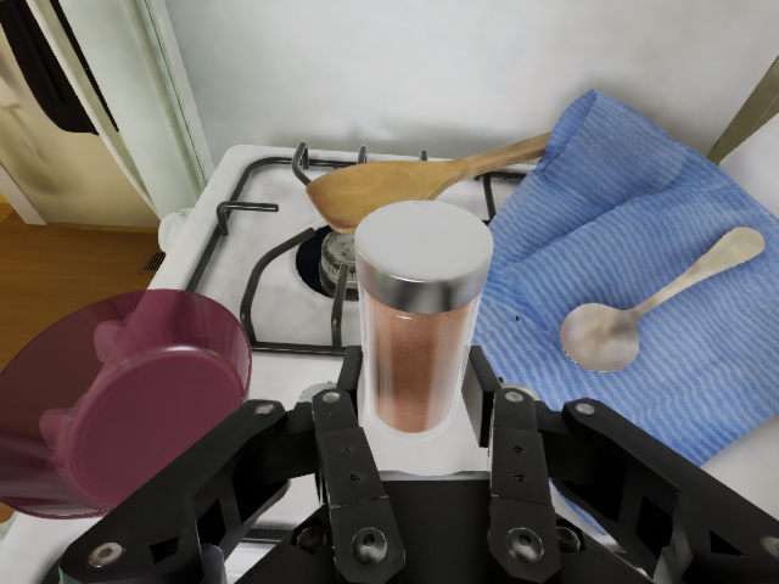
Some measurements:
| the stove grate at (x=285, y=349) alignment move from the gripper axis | left by 78 millimeters, down by 38 millimeters |
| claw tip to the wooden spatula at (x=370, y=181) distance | 206 millimeters |
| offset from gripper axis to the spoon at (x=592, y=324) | right by 112 millimeters, down by 14 millimeters |
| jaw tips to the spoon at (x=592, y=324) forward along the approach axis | 79 millimeters |
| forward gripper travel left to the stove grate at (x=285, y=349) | 94 millimeters |
